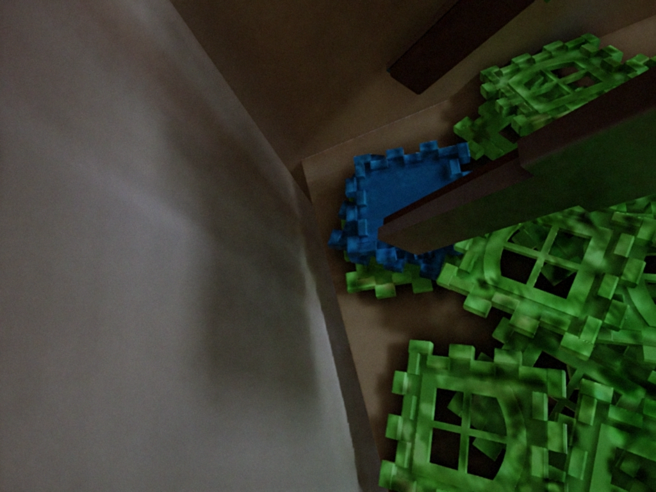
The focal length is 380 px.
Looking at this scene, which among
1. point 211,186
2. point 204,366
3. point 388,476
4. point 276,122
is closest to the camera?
point 204,366

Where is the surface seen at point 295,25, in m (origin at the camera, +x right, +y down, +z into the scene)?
(-0.012, -0.082, 0.142)

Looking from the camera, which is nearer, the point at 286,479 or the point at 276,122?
the point at 286,479

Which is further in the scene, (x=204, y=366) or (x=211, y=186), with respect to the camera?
(x=211, y=186)

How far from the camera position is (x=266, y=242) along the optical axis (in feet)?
0.43

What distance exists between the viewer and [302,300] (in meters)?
0.15

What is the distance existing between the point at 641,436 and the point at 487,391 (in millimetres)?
39

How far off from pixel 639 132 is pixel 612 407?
0.276ft

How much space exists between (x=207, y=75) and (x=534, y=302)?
13.4cm

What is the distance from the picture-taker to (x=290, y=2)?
0.444ft

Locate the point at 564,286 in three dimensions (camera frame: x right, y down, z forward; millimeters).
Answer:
(85, 14, 138)

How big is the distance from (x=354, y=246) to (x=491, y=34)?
0.278 feet

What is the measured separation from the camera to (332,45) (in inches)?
5.99

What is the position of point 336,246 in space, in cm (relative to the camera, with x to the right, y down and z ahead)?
(0.3, 0.0, 16.4)

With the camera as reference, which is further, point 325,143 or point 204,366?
point 325,143

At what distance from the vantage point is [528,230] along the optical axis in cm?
14.4

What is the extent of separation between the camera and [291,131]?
184 mm

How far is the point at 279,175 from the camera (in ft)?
0.60

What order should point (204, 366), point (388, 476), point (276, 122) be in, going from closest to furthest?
point (204, 366) < point (388, 476) < point (276, 122)

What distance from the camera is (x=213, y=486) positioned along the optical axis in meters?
0.06

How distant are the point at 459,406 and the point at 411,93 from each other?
13.6cm

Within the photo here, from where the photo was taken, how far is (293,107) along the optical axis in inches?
6.82

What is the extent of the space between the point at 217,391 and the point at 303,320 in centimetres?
6.6
